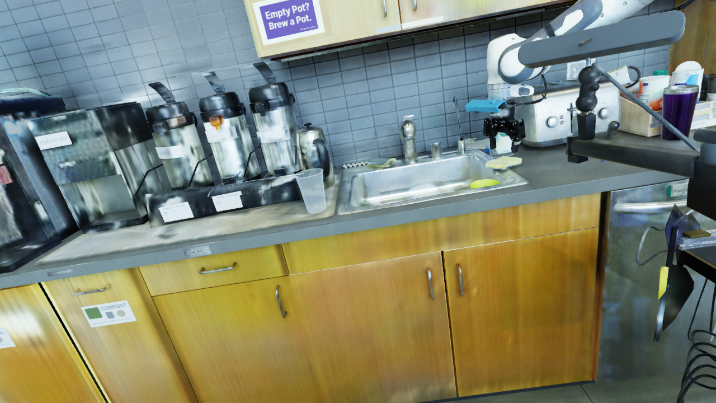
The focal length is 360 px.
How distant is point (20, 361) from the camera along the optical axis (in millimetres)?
1165

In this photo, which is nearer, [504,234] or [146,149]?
[504,234]

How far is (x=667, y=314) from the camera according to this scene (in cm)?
78.4

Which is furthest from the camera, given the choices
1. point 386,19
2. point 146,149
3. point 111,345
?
point 146,149

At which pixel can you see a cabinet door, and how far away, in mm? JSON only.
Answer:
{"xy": [504, 312], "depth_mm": 1129}

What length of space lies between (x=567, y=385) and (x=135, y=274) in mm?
1559

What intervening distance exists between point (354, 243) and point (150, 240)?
642 millimetres

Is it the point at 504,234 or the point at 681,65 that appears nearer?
the point at 504,234

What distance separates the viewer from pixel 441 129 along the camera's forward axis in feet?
4.94

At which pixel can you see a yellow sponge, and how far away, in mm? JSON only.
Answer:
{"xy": [498, 164], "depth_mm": 1145}

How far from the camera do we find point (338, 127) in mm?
1501

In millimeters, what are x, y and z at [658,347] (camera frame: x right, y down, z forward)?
(967, 471, 1149)

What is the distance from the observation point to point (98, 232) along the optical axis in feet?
4.20

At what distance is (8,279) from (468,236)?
136.2 cm

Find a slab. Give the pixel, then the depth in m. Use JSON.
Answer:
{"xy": [215, 226], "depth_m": 1.120}

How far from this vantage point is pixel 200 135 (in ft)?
4.96

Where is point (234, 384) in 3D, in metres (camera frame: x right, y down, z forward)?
(-0.426, 0.633, 1.232)

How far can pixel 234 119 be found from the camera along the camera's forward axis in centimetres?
126.9

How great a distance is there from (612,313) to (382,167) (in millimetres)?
902

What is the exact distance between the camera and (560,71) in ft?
4.69
